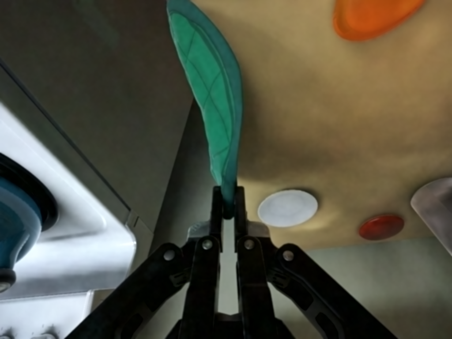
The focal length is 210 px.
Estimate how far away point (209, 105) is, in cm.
15.7
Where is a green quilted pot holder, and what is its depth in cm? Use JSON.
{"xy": [221, 124], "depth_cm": 14.5}
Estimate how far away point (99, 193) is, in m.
0.35
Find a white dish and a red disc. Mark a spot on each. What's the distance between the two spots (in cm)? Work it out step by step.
White dish: pixel (303, 205), depth ≈ 35.1 cm
Red disc: pixel (372, 226), depth ≈ 38.0 cm
Offset across the image ≈ 13.9 cm
Depth offset = 38.0 − 35.1 = 2.9 cm
Distance = √(offset across the image² + depth offset²) = √(13.9² + 2.9²) = 14.2 cm
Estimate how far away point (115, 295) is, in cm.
8.9
